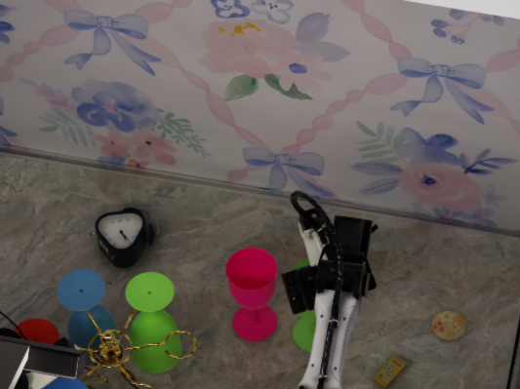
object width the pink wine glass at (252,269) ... 0.07 m
